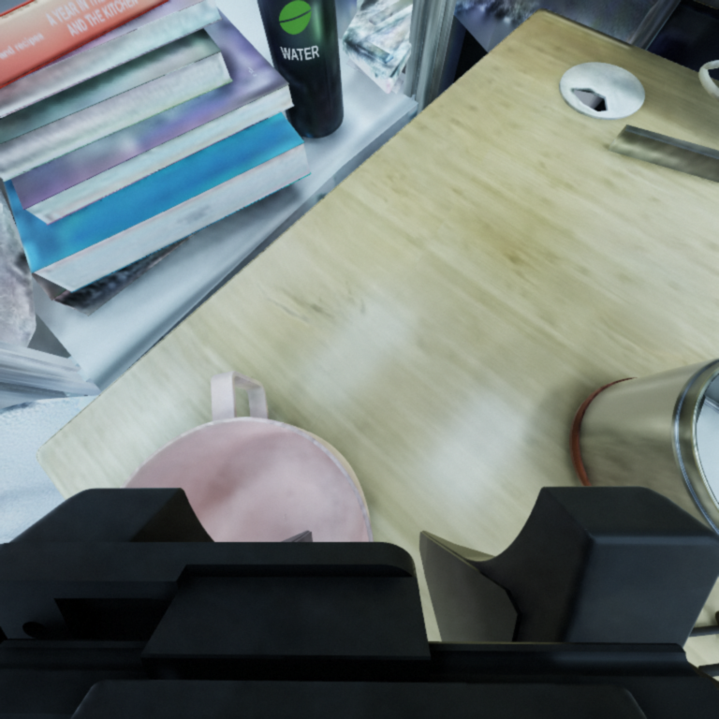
Operator: Which of the two, the stacked book at column 166, row 30 or point column 618, row 459, is further from the camera? Tell me briefly.
Robot: The stacked book at column 166, row 30 is more distant.
Operator: I'd like the distance from the camera to the purple book at column 166, row 132. [mm] Tell me briefly.
Robot: The depth is 257 mm.
Operator: Tell me which of point column 632, row 97 and the blue book at column 64, row 246 sits nearer to the lens. Tell me briefly.
Robot: The blue book at column 64, row 246 sits closer.
Operator: Camera-to-point column 135, row 103 range (mm)? Tell me briefly.
Robot: About 250 mm.
